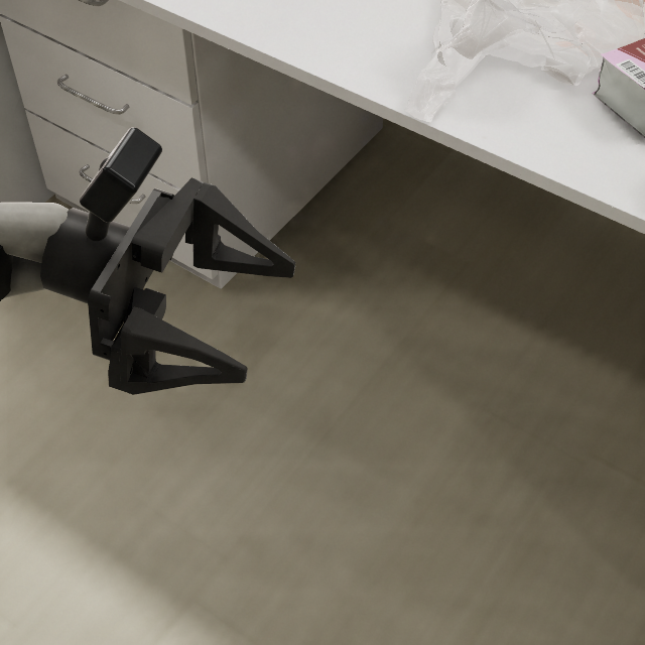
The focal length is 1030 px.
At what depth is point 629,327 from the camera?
181.2cm

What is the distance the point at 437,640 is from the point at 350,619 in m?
0.127

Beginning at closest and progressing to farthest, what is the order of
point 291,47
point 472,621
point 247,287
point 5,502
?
1. point 291,47
2. point 472,621
3. point 5,502
4. point 247,287

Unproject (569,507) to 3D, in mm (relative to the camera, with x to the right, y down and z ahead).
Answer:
(381, 285, 1588)

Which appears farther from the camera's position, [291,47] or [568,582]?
[568,582]

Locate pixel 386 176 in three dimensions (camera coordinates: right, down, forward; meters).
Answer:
(0.127, -0.289, 2.050)

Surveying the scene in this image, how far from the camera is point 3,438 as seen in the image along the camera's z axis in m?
1.662

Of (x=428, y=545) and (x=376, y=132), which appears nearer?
(x=428, y=545)

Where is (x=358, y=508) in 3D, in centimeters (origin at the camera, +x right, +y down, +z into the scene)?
(5.5, 28.6, 158.5)

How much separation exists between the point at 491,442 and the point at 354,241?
1.616 feet

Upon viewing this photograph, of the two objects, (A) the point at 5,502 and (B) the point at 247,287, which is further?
(B) the point at 247,287

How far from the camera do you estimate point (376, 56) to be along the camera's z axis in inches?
42.67

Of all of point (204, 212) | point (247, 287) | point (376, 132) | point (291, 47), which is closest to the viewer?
point (204, 212)

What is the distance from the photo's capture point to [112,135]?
1704 mm

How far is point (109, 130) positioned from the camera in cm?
170.0

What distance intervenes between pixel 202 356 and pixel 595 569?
1.075 meters

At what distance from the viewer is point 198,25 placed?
1121 millimetres

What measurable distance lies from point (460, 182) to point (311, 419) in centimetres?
63.0

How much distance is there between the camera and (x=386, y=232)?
1954mm

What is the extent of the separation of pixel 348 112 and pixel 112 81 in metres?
0.526

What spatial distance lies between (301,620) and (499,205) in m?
0.919

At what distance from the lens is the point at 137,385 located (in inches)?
25.38

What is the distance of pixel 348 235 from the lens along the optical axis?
6.394 ft
